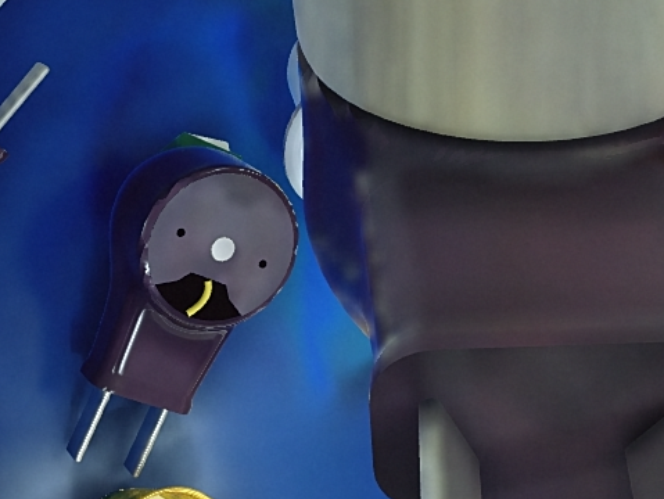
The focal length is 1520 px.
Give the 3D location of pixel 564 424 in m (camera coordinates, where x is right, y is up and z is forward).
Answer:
(0.014, -0.011, 0.091)

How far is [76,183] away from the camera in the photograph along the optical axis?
32.1 cm

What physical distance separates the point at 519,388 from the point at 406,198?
0.017 meters

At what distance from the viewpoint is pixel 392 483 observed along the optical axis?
0.094 metres

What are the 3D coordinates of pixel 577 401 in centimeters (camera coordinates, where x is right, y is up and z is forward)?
(1.5, -0.9, 9.0)

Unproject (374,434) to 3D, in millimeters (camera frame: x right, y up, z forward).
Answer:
(3, -11, 92)

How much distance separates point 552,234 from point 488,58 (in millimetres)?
12

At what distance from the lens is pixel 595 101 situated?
0.325ft

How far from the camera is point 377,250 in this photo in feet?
0.324

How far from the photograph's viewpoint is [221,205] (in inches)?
11.79

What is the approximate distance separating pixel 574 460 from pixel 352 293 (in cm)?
2.5

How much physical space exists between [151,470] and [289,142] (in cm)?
7.5

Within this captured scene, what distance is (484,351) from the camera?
0.088m

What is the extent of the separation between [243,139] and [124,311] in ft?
0.195

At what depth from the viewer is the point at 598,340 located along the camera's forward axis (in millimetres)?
87

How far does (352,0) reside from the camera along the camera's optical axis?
0.100 m

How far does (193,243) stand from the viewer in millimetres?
299
